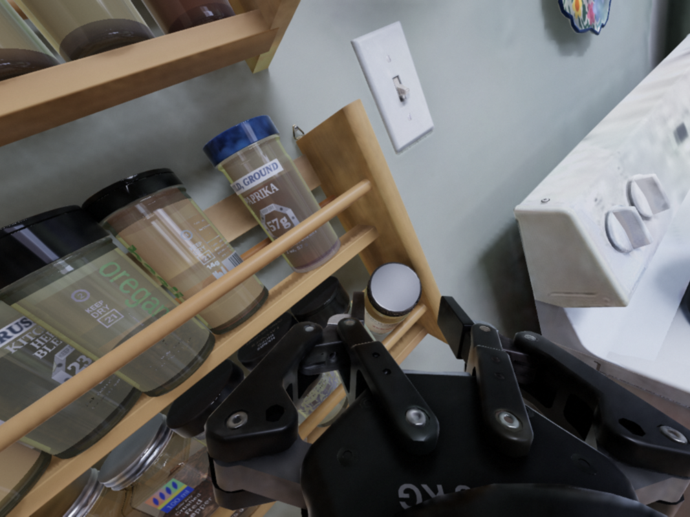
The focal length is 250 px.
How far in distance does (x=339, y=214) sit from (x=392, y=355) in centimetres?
15.7

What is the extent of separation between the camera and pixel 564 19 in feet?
1.327

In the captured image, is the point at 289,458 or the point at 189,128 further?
the point at 189,128

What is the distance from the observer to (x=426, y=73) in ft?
0.964

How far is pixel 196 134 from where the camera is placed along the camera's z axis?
205 millimetres

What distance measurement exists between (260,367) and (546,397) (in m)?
0.120

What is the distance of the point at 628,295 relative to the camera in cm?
25.3

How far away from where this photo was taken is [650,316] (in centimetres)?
32.5

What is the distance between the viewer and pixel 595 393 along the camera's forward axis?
0.078 metres

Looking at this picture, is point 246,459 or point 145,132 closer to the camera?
point 246,459

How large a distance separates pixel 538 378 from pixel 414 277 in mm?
101

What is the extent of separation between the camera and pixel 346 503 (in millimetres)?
53

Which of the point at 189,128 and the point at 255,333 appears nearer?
the point at 255,333

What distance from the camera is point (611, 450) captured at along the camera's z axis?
65 mm

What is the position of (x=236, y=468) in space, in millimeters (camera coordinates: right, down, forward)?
(-27, 55, 68)

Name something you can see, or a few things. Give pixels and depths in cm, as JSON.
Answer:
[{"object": "wall spice rack", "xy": [366, 196], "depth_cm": 19.5}, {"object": "spice bottle", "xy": [268, 197], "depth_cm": 17.4}]

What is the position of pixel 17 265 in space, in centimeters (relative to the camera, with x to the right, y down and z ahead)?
(-13.4, 0.3, 11.7)

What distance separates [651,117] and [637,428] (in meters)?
0.504
